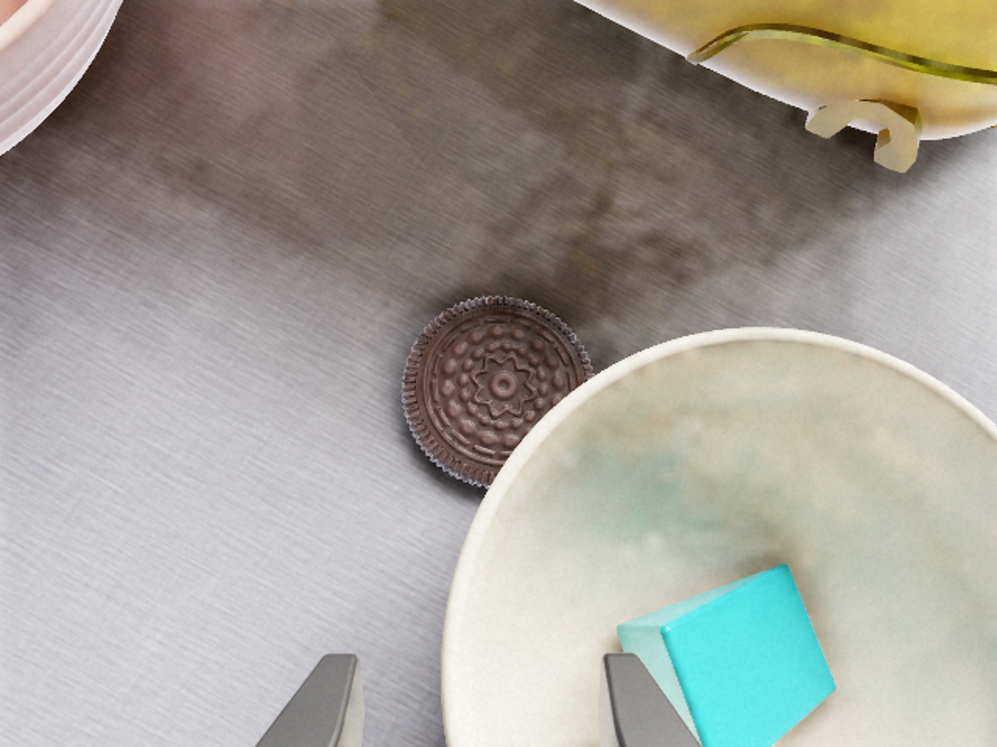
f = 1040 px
Prompt: How do I get my jaws over to point (223,161)? Need all three directions.
Response: 6.2 cm to the left, 1.6 cm up, 14.5 cm forward

Prompt: sideways offset point (782,434) vs gripper
Response: 6.1 cm to the right

Prompt: Gripper aimed at point (455,240), within 2 cm?
Response: yes

Prompt: If the hand keeps moving straight where it points, how far until the fingertips are level with point (782,434)?
Response: 8.9 cm

Prompt: Tell me how much farther the gripper must advance to line up with point (455,240).
Response: 13.9 cm

